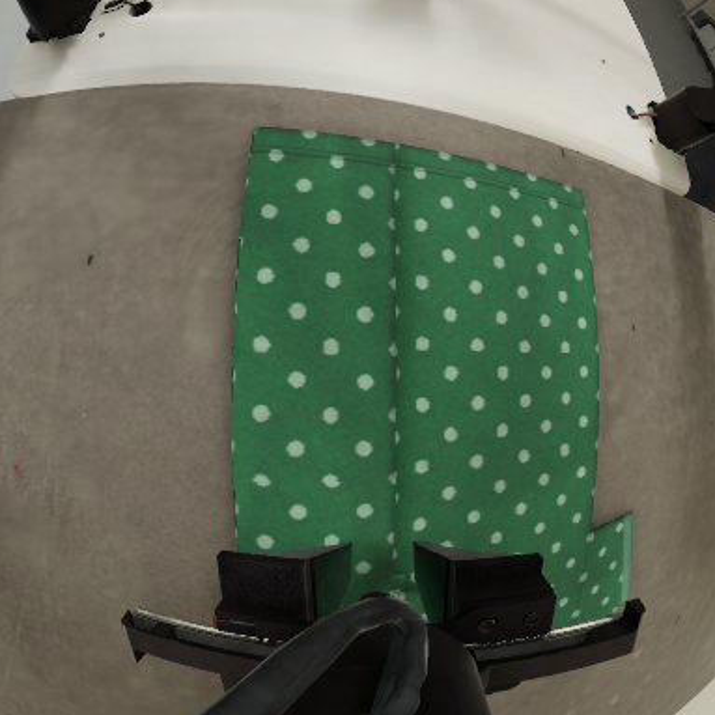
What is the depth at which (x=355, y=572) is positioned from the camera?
20.5 centimetres

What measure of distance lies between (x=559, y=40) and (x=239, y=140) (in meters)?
0.334

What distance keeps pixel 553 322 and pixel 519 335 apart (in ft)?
0.102

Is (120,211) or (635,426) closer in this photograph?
(120,211)

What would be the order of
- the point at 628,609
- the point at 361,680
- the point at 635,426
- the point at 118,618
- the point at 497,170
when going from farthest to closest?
the point at 635,426, the point at 497,170, the point at 118,618, the point at 628,609, the point at 361,680

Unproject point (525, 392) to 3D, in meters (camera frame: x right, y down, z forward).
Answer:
(0.106, 0.024, 0.238)

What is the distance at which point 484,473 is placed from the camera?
22.9cm

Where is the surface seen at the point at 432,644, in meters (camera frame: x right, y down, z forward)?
(0.016, 0.069, 0.078)

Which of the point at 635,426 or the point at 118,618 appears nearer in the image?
the point at 118,618

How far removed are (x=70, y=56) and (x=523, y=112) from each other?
1.159 feet

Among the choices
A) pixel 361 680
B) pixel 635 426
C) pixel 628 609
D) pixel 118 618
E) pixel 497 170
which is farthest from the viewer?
pixel 635 426

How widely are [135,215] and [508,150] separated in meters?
0.256

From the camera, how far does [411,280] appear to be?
0.223 meters

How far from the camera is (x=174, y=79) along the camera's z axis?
198 mm

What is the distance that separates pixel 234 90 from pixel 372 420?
0.222 meters

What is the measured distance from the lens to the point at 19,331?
17.5cm

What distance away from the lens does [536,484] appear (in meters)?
0.238

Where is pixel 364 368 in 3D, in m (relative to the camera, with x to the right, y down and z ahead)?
(0.004, 0.006, 0.211)

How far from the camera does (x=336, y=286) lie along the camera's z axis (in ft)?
0.687

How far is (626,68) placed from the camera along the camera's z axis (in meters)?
0.294

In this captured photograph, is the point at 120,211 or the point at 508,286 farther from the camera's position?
the point at 508,286

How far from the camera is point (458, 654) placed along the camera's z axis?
0.257ft

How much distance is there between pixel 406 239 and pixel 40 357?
0.743 ft
